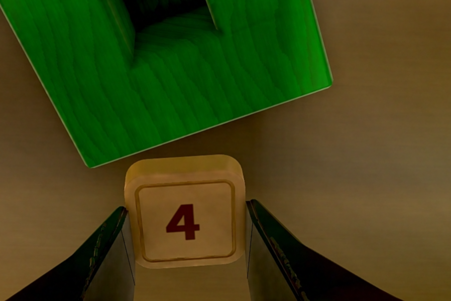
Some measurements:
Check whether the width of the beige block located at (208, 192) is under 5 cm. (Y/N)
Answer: Y
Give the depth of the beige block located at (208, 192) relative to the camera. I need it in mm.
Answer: 141 mm.
